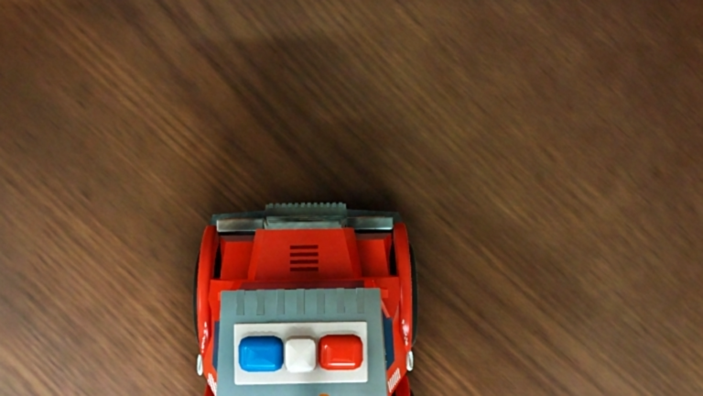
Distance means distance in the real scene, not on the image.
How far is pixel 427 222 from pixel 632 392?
0.279 feet

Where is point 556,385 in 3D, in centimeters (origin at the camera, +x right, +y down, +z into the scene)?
(6.5, 5.9, 23.6)

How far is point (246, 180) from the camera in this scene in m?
0.23

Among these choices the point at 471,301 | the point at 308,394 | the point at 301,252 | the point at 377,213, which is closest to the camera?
the point at 308,394

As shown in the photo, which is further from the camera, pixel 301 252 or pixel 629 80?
pixel 629 80

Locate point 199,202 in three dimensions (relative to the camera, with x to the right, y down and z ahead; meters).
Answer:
(-0.048, 0.001, 0.234)

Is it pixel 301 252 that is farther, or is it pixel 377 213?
pixel 377 213

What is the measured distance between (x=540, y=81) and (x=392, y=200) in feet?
0.20

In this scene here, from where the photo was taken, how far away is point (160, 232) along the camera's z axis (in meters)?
0.23

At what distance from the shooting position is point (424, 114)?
0.24m

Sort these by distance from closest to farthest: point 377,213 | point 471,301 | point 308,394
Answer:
point 308,394, point 377,213, point 471,301

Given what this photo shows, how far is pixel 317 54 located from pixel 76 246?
0.10m

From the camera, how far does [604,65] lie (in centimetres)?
23.8

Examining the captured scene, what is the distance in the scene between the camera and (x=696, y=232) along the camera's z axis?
0.24 metres

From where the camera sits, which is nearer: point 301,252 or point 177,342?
point 301,252

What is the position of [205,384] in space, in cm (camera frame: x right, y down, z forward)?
(-4.6, 5.8, 23.3)

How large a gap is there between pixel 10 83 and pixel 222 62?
0.07 metres

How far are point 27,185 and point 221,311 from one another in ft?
0.33

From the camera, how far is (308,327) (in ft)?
0.55

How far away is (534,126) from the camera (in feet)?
0.78

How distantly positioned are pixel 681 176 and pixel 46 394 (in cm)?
21.2

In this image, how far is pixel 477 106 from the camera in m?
0.24

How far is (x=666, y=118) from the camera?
0.782 feet
